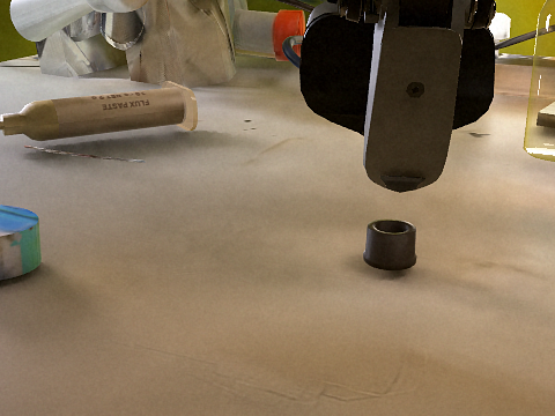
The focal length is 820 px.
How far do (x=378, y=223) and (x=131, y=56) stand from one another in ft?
1.059

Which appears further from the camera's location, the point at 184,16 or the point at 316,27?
the point at 184,16

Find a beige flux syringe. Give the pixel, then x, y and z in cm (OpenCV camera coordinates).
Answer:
[93, 119], at (-8.5, -4.1, 38.5)

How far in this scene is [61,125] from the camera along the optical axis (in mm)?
378

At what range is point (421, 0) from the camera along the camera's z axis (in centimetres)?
18.4

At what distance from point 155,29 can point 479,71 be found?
0.305 m

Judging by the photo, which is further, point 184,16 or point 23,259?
point 184,16

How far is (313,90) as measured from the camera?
252 millimetres

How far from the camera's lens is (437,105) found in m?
0.200

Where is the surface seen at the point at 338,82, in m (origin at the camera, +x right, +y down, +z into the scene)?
(0.019, -0.038, 0.252)

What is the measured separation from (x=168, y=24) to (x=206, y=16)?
0.028 metres

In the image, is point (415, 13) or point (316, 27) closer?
point (415, 13)

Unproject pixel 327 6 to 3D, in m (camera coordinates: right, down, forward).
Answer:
(0.016, -0.063, 0.255)

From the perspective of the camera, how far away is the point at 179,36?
0.510 metres

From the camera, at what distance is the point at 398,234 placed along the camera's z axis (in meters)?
0.242

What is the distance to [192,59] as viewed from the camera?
51.9 cm

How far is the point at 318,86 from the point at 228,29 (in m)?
0.317

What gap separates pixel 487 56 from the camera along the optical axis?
24.7 centimetres
